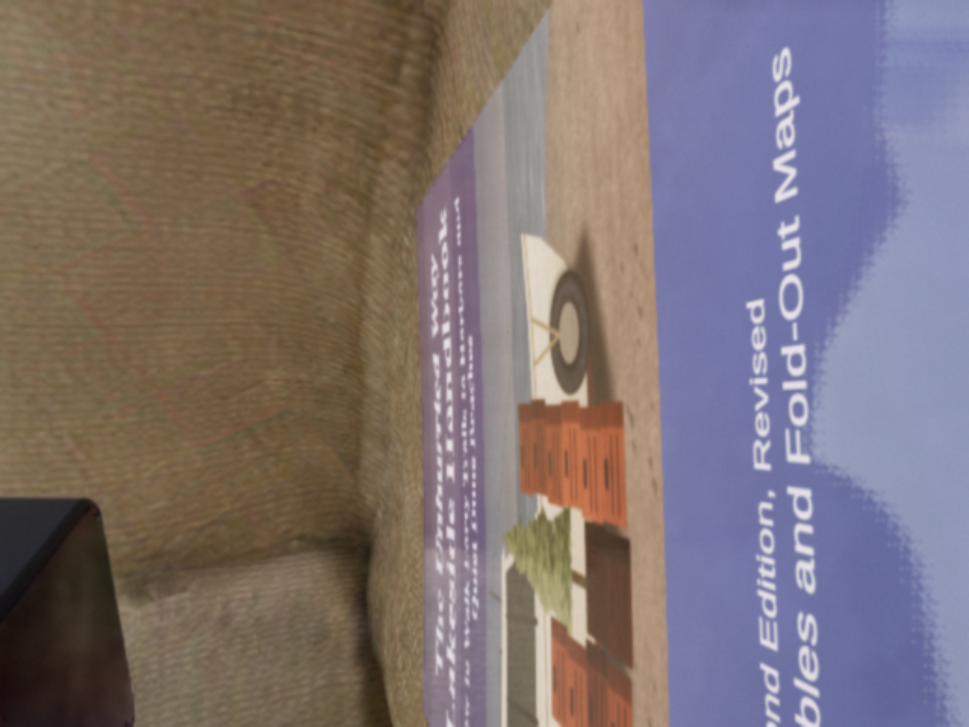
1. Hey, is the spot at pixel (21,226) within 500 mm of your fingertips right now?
yes
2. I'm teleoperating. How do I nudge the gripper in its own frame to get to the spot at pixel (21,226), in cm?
left by 18.4 cm, down by 3.5 cm, forward by 27.5 cm
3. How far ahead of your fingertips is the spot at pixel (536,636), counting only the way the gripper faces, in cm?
6.1 cm
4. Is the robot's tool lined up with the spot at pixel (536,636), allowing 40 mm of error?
no
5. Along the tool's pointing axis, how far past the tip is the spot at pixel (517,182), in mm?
98 mm
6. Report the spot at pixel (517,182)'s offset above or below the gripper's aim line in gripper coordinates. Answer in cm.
up by 1.4 cm
